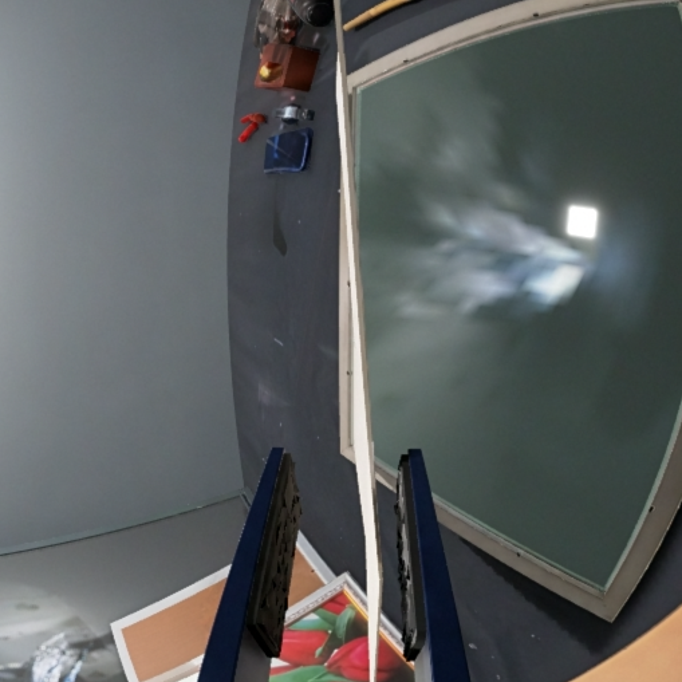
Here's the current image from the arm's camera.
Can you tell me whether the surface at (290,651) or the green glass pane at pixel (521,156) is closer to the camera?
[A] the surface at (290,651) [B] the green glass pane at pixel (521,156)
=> [B]
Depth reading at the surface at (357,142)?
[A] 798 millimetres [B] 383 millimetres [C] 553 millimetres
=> [B]
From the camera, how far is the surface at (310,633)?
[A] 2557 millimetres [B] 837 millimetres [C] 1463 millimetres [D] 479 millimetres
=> [D]
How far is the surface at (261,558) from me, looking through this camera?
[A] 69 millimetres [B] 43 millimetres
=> [A]
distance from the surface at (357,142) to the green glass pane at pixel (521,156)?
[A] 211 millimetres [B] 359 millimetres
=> [A]
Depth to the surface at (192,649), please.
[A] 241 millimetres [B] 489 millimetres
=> [B]
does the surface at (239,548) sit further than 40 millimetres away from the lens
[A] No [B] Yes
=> [B]
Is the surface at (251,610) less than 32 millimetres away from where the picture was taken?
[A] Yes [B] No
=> [B]
